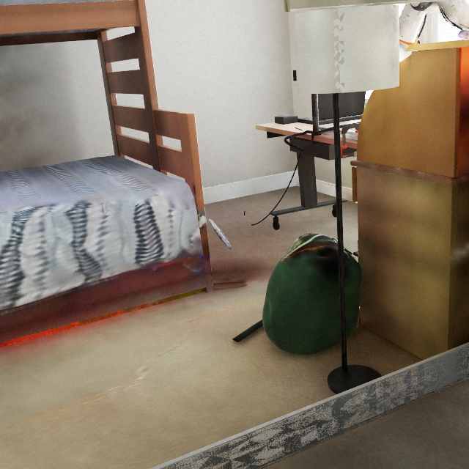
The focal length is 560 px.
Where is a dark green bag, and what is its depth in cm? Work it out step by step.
Pixel: (314, 272)
Opposite edges: (286, 253), (286, 351)
Size in pixels = 351 − 253 = 98 px
True size ≈ 39.6 cm
Distance from the camera = focal length × true size / size in pixels = 560 × 39.6 / 98 = 226.3 cm
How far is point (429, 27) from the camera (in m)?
3.377
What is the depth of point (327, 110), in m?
3.497
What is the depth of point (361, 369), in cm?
205.9
